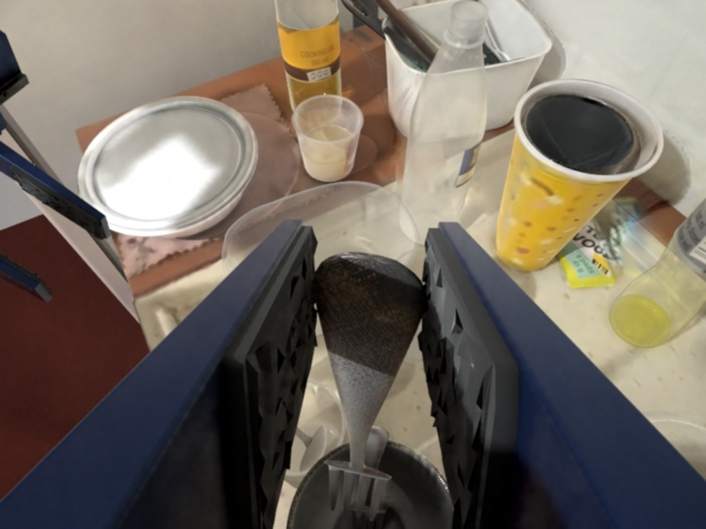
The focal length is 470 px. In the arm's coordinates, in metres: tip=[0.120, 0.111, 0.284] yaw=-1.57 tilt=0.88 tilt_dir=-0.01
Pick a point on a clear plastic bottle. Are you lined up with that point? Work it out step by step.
Clear plastic bottle: at (456, 79)
Spot straight below the gripper: (363, 492)
Offset right in the picture ~ 0.068 m
Offset up in the picture ~ 0.280 m
Picture right, in the arm's axes = (cos(yaw), sin(yaw)) = (cos(-1.57), sin(-1.57)) = (0.001, -1.000)
Picture up, in the arm's axes = (-sin(yaw), cos(yaw)) = (1.000, 0.001)
Move = offset right * picture right + offset up * picture up = 0.068 * (0.001, -1.000) + 0.280 * (1.000, 0.001) = (0.280, -0.068) m
Target = tip + move = (0.120, 0.111) + (0.280, -0.068) = (0.400, 0.043) m
Distance to move = sqrt(0.280**2 + (-0.068)**2) = 0.288 m
Lined up (within 0.02 m)? 0.288 >= 0.02, so no
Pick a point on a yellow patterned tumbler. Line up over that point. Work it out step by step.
Yellow patterned tumbler: at (547, 218)
Spot straight below the gripper: (363, 492)
Offset right in the picture ~ 0.161 m
Offset up in the picture ~ 0.221 m
Picture right, in the arm's axes = (cos(yaw), sin(yaw)) = (cos(-1.57), sin(-1.57)) = (0.001, -1.000)
Picture up, in the arm's axes = (-sin(yaw), cos(yaw)) = (1.000, 0.001)
Move = offset right * picture right + offset up * picture up = 0.161 * (0.001, -1.000) + 0.221 * (1.000, 0.001) = (0.221, -0.161) m
Target = tip + move = (0.120, 0.111) + (0.221, -0.161) = (0.341, -0.050) m
Distance to move = sqrt(0.221**2 + (-0.161)**2) = 0.273 m
Lined up before the move (within 0.02 m)? 0.273 >= 0.02, so no
